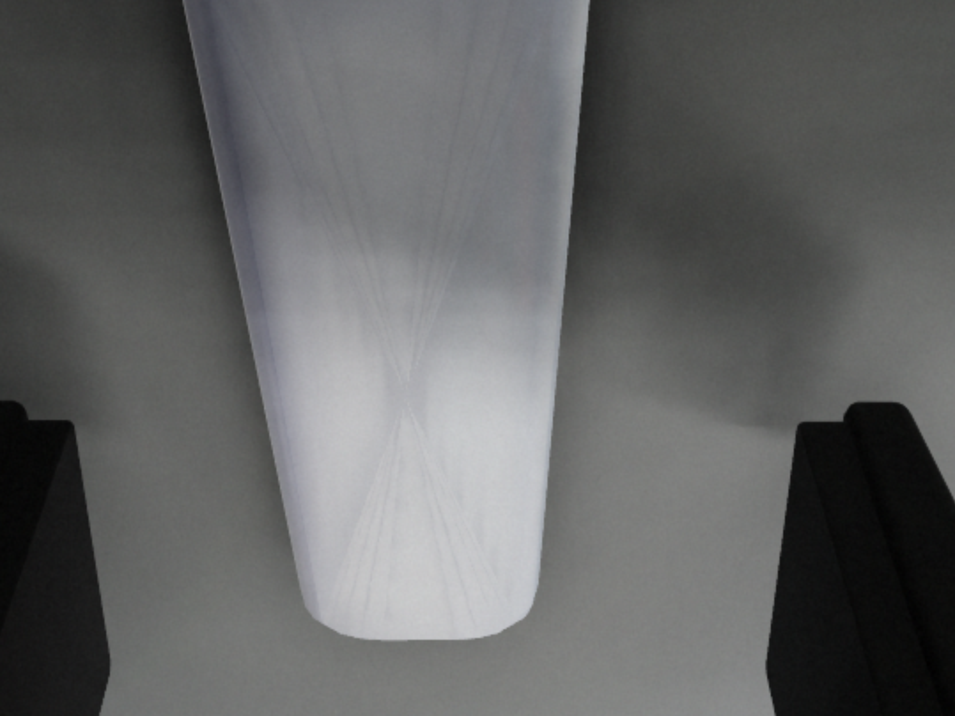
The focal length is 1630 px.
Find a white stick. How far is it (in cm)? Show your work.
Location: (427, 238)
Endpoints: (227, 222), (570, 222)
Apparent size = 570 - 227 = 343 px
Physical size ~ 2.0 cm
Distance = focal length * physical size / apparent size = 1630 * 2.0 / 343 = 9.5 cm
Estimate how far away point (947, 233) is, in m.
0.107
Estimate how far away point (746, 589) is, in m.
0.153
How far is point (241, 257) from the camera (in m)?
0.097
